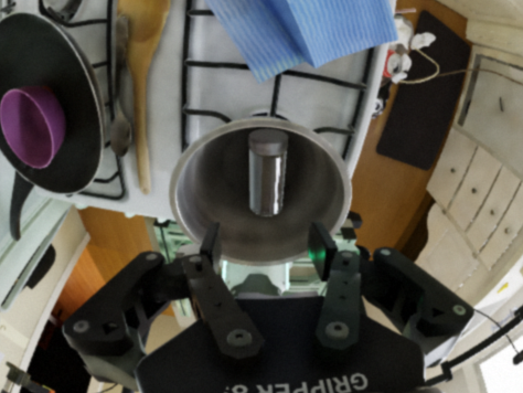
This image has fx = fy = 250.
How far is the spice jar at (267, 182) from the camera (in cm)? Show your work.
Real span ≈ 3.9 cm
Edge pixels: (249, 182), (283, 183)
Apparent span = √((283 - 249)² + (183 - 182)²) = 34 px
Distance from the camera = focal length · real span / apparent span = 250 · 3.9 / 34 = 28.7 cm
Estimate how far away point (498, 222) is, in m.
0.760
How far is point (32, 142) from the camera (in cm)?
27.5
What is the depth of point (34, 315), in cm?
102.8
